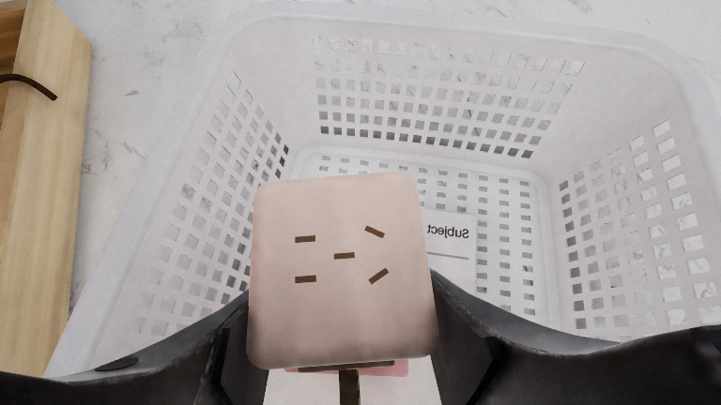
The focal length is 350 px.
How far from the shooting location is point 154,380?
61 millimetres

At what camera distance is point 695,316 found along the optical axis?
151 millimetres

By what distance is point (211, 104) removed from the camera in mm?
185

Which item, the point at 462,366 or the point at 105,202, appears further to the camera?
the point at 105,202

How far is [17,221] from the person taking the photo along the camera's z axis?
0.215 m

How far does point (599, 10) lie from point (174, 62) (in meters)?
0.424

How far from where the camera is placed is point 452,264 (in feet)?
0.790

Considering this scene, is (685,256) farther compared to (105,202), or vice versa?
(105,202)

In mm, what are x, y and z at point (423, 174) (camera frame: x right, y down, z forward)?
(50, -22, 275)

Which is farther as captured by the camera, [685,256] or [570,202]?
[570,202]

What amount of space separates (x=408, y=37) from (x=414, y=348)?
17.4 cm

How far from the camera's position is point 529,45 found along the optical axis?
7.73 inches

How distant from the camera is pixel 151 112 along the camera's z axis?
30.8 cm

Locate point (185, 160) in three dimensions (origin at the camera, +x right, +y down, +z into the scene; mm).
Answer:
(-85, -20, 170)

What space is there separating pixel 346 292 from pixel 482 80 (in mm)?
280

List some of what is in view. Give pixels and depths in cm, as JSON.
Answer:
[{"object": "beige socket cube", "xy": [308, 298], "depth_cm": 10.3}, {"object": "white plastic basket", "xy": [615, 107], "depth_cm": 20.9}]

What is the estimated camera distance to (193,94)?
17.8cm

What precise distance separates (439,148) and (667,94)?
133 millimetres
